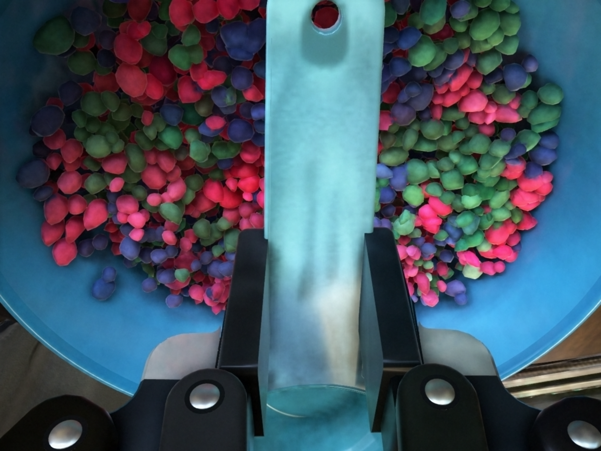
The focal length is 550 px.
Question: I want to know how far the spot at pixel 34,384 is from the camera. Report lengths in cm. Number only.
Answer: 114.6

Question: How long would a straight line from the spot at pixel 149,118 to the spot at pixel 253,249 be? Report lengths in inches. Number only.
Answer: 2.2

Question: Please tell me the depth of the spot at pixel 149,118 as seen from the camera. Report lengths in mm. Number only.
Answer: 142

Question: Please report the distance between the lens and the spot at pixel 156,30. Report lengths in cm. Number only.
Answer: 13.0

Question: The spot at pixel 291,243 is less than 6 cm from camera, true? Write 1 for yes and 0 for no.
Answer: 0

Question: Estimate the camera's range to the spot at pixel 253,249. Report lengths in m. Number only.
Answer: 0.109

